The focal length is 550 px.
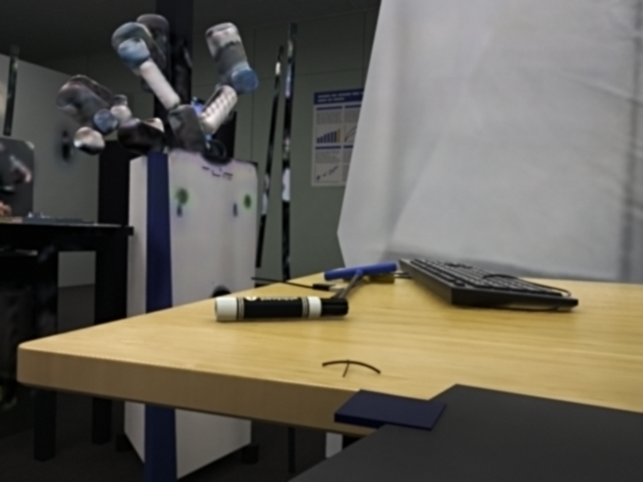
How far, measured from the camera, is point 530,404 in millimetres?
189

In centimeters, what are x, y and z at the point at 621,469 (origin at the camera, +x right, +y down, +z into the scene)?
(7.6, 5.8, 13.9)

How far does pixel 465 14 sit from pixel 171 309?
106.7cm

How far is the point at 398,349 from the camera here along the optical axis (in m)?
0.365

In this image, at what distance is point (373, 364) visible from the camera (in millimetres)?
323

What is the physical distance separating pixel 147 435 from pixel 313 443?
0.696 metres

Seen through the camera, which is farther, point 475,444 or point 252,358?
point 252,358

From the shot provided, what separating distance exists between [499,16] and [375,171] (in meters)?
0.448

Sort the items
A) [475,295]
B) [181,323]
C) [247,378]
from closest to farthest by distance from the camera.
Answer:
[247,378] < [181,323] < [475,295]

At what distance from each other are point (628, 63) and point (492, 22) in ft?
1.002

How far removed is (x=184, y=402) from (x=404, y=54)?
1156 millimetres

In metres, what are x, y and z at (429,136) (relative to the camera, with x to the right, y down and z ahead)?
(0.257, -0.248, 1.293)

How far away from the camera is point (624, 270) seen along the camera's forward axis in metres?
1.201

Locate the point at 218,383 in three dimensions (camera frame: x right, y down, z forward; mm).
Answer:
(-56, 78, 297)

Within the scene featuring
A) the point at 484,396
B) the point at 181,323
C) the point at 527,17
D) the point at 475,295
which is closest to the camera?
the point at 484,396

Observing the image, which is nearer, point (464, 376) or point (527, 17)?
point (464, 376)

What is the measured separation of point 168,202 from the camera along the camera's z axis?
4.781ft

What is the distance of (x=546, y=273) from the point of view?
124.1 centimetres

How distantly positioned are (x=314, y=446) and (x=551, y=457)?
1.907 meters

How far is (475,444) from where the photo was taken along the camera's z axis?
15.2cm

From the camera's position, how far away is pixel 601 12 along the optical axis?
1198mm

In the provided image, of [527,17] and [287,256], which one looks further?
[287,256]

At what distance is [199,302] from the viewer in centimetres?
54.9
